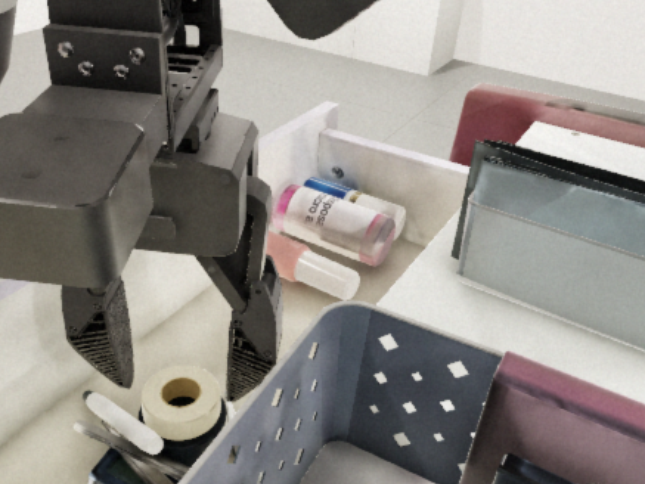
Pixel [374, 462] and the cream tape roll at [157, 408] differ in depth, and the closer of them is pixel [374, 462].
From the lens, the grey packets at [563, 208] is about 31 cm away.
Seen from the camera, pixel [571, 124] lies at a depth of 142 cm.
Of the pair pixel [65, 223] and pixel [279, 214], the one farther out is pixel [279, 214].
